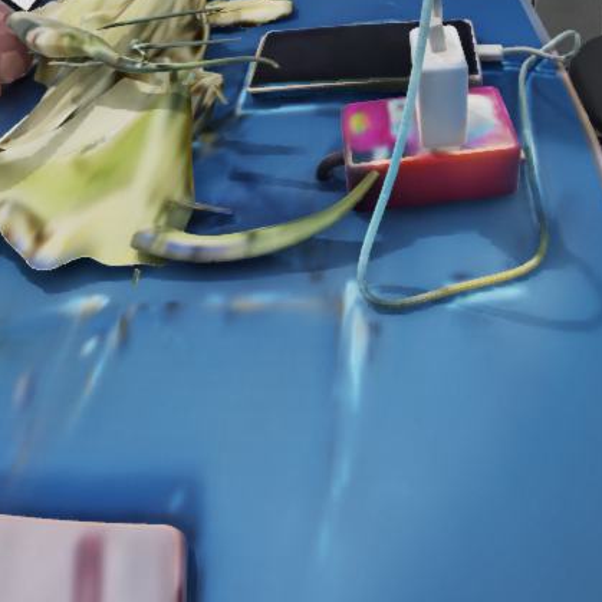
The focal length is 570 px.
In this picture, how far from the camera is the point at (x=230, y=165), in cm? 36.3 centimeters
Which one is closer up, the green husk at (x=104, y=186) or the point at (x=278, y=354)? the point at (x=278, y=354)
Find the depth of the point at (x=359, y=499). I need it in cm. 24.0 centimeters
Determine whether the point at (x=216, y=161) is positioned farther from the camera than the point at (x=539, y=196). yes
